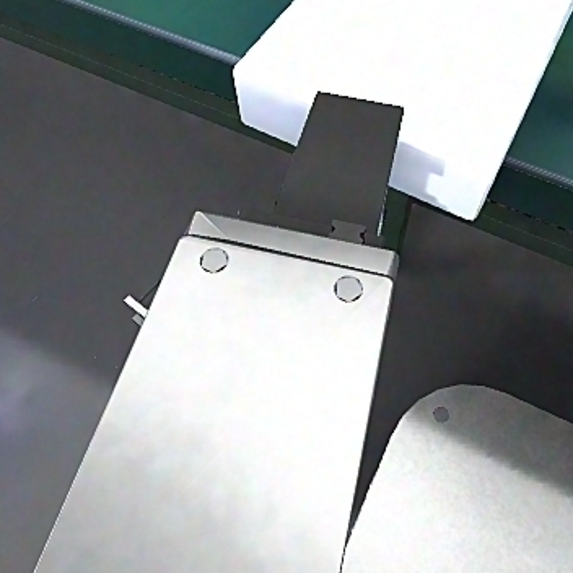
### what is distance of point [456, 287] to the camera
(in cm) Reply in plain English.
Somewhere near 100.4 cm.

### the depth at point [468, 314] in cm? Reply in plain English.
98.1 cm, roughly.

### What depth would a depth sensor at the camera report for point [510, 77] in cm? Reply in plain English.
Roughly 20.7 cm from the viewpoint.

